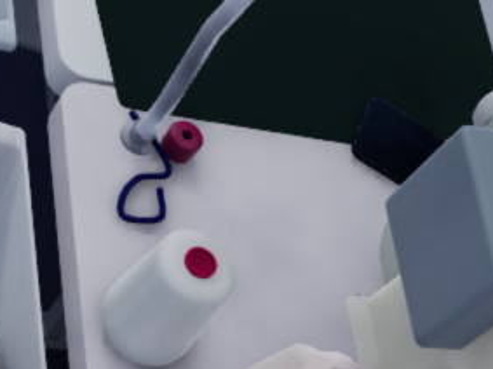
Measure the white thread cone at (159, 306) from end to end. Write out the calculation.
Real span ≈ 12.0 cm
Edge pixels: (117, 349), (221, 245)
Apparent span = sqrt((221 - 117)^2 + (349 - 245)^2) = 147 px
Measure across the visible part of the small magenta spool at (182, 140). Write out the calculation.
Real span ≈ 3.7 cm
Edge pixels: (167, 156), (196, 127)
Apparent span = sqrt((196 - 167)^2 + (156 - 127)^2) = 41 px
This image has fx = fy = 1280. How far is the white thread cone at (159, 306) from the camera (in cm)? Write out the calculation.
Distance from the camera = focal length * real span / apparent span = 1280 * 12.0 / 147 = 104.5 cm
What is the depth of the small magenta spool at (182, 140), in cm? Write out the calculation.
Distance from the camera = focal length * real span / apparent span = 1280 * 3.7 / 41 = 115.5 cm
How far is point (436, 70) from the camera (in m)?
1.35
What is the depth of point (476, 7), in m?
1.43
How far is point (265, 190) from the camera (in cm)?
116.6
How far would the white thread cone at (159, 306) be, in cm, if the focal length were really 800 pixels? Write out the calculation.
Distance from the camera = focal length * real span / apparent span = 800 * 12.0 / 147 = 65.3 cm
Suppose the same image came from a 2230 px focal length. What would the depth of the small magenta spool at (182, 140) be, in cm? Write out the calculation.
Distance from the camera = focal length * real span / apparent span = 2230 * 3.7 / 41 = 201.2 cm
